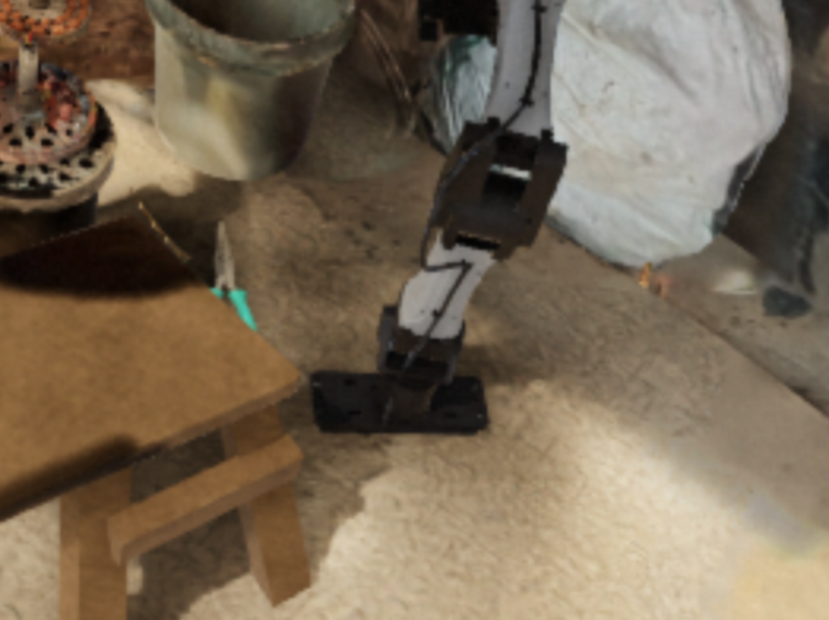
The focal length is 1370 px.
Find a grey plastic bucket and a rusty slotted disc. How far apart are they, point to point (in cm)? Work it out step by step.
Grey plastic bucket: pixel (270, 55), depth ≈ 153.8 cm
Rusty slotted disc: pixel (20, 93), depth ≈ 127.1 cm
Gap in the image plane ≈ 21.0 cm
Depth gap = 153.8 - 127.1 = 26.7 cm
Total distance = √(gap in the image plane² + depth gap²) = √(21.0² + 26.7²) = 34.0 cm
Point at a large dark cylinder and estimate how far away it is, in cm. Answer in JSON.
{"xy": [68, 185], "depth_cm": 127.9}
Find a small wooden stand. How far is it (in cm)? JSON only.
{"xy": [105, 378], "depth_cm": 113.3}
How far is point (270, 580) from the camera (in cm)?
133.7
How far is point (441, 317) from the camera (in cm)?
136.9
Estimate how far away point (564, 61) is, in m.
1.681
